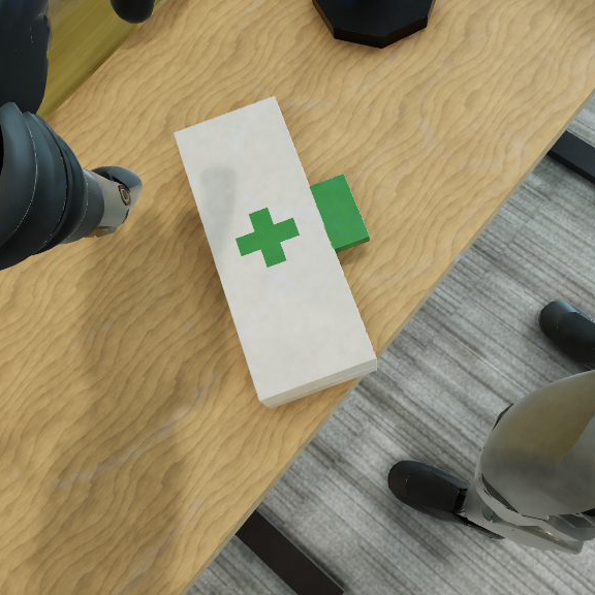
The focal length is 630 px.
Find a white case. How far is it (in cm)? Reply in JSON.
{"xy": [267, 249], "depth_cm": 30.5}
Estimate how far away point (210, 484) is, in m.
0.305
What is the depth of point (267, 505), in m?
1.041
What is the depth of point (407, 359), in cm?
108.6
